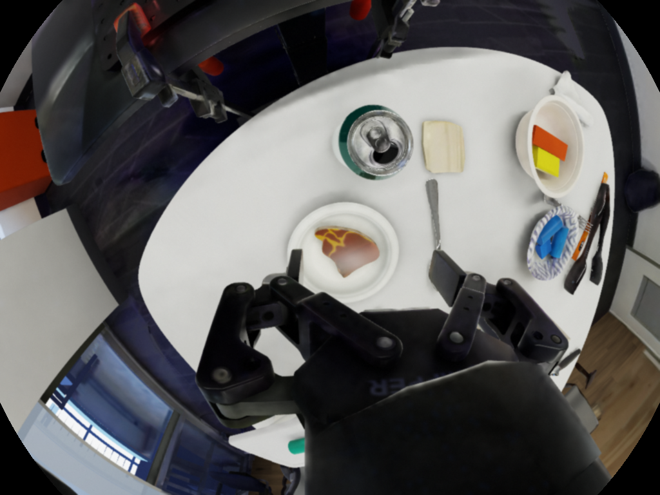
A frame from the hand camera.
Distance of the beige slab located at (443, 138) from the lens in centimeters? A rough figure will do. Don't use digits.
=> twenty-eight centimetres
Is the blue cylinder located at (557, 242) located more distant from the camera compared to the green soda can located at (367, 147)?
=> yes
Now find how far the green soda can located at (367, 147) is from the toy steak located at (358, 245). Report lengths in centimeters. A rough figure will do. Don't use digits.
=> sixteen centimetres
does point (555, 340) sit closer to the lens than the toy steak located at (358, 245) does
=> yes
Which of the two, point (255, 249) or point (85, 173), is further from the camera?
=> point (85, 173)
